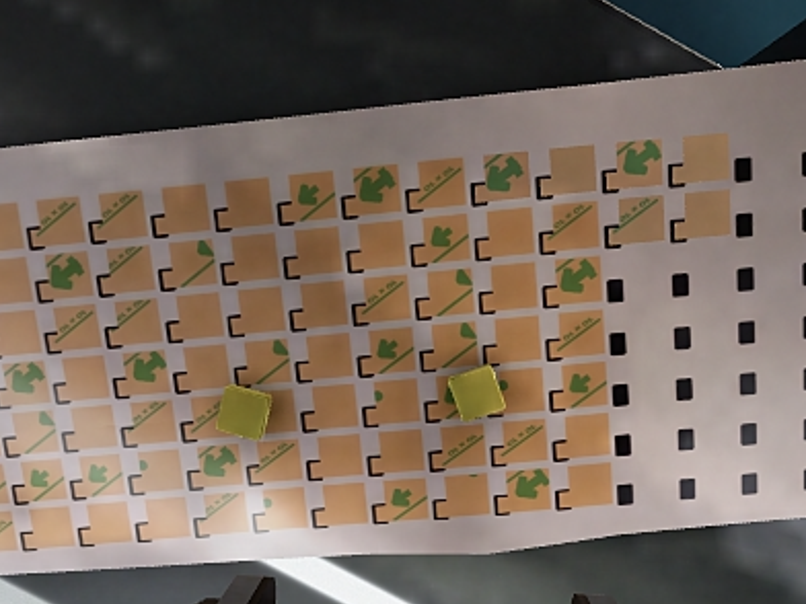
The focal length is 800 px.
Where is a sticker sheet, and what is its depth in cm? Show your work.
Pixel: (796, 331)
Edges: (361, 109), (411, 554)
Apparent span = sqrt((411 - 361)**2 + (554 - 109)**2) = 448 px
True span ~ 10.4 cm
Distance from the camera = focal length * true span / apparent span = 800 * 10.4 / 448 = 18.6 cm
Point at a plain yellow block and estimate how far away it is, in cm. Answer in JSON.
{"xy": [469, 385], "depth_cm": 18.2}
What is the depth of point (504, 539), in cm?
19.3
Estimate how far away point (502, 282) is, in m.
0.183
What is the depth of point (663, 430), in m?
0.187
